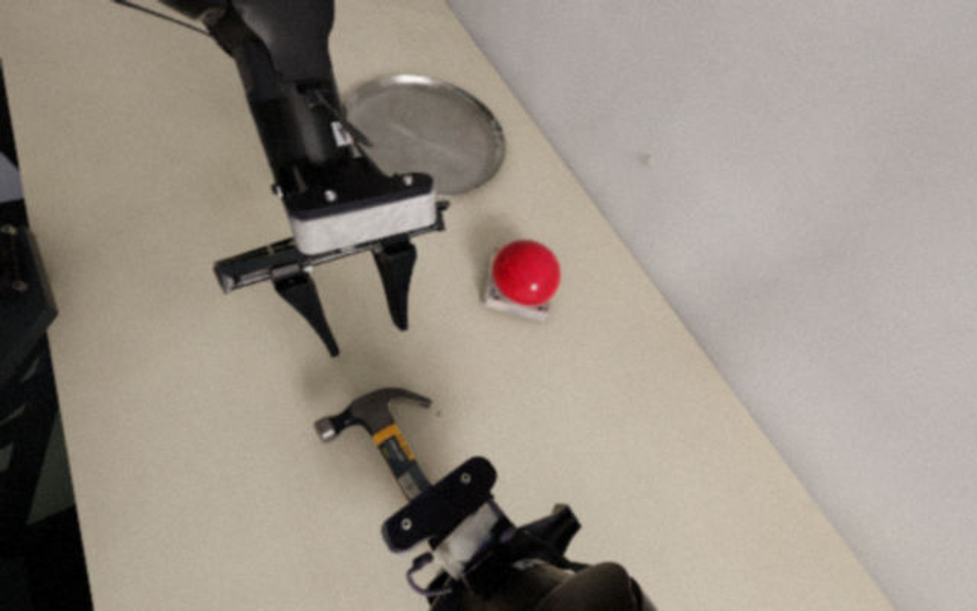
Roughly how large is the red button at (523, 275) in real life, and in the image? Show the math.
Actual span: about 9.8 cm
Edge pixels: (514, 314), (533, 240)
Apparent span = sqrt((533 - 514)^2 + (314 - 240)^2) = 76 px
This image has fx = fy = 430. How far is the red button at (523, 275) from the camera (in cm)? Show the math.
Depth = focal length * actual span / apparent span = 430 * 9.8 / 76 = 55.4 cm
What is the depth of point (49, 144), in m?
0.524
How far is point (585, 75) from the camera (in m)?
0.617
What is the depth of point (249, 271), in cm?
28.7
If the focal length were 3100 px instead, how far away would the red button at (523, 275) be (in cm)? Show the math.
Depth = focal length * actual span / apparent span = 3100 * 9.8 / 76 = 399.7 cm
